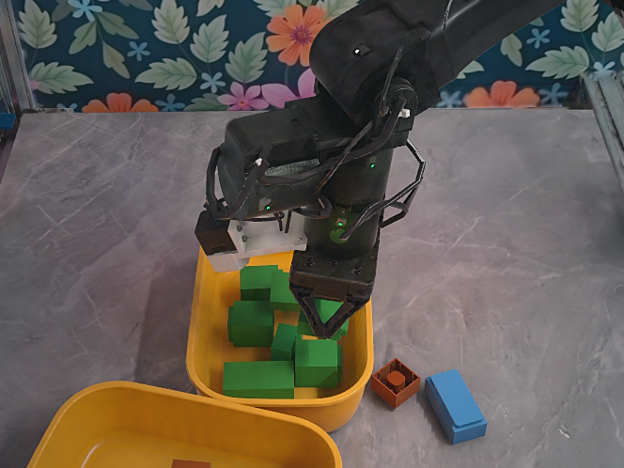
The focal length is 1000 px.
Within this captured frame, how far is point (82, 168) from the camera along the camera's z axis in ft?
3.819

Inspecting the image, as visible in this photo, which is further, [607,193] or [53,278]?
[607,193]

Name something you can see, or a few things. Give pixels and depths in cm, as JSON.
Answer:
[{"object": "blue toy brick", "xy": [457, 397], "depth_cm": 89.5}, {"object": "green toy brick", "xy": [327, 359], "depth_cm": 91.3}, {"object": "brown toy brick", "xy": [389, 388], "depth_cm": 91.7}]

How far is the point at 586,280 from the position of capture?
1034 millimetres

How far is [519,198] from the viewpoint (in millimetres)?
1126

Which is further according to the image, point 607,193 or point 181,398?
point 607,193

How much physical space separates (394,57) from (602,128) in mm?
618

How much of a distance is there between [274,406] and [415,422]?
144 mm

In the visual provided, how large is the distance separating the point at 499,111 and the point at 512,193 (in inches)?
5.98

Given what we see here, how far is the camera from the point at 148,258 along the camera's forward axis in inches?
41.58

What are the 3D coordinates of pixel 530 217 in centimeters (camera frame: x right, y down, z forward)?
(24.0, -1.8, 110.3)

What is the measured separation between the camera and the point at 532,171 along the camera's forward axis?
1.160 meters

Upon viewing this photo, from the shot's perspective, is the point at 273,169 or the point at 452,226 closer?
the point at 273,169

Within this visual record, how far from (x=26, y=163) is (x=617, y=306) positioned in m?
0.681

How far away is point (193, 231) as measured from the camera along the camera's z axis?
3.564 feet

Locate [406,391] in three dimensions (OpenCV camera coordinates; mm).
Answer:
(85, 142, 907)

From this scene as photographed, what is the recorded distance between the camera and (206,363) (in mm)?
937

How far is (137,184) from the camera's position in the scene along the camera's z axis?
114.3cm
